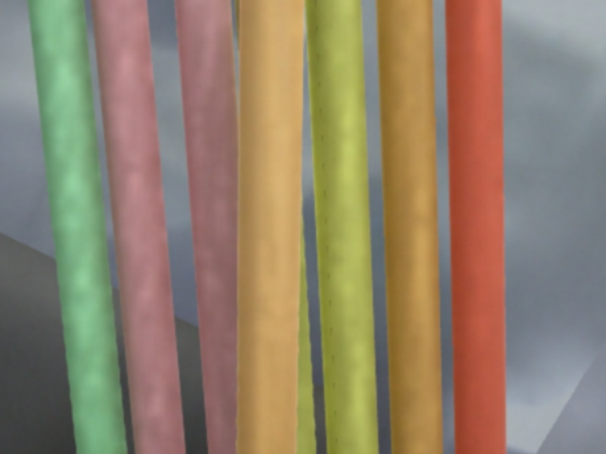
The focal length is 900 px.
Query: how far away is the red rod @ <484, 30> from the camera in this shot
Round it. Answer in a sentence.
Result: Looking through the camera, the red rod @ <484, 30> is about 9 centimeters away.
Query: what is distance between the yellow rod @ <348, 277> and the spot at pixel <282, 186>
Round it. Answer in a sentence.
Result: The estimated distance from the spot at pixel <282, 186> to the yellow rod @ <348, 277> is 2 centimeters.
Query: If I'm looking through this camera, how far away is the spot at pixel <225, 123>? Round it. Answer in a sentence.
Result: In this image, the depth of the spot at pixel <225, 123> is roughly 10 centimeters.
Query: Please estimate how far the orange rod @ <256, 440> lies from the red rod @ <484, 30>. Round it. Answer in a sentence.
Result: The orange rod @ <256, 440> and the red rod @ <484, 30> are 5 centimeters apart.
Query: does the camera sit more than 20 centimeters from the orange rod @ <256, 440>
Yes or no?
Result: no
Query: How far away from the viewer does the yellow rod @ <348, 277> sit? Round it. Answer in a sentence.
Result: Measured from the camera, the yellow rod @ <348, 277> is 10 centimeters away.
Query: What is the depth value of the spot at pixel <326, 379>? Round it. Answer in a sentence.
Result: The camera depth at the spot at pixel <326, 379> is 10 centimeters.
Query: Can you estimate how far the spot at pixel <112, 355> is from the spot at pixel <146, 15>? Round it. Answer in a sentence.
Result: The real-world distance between the spot at pixel <146, 15> and the spot at pixel <112, 355> is approximately 4 centimeters.
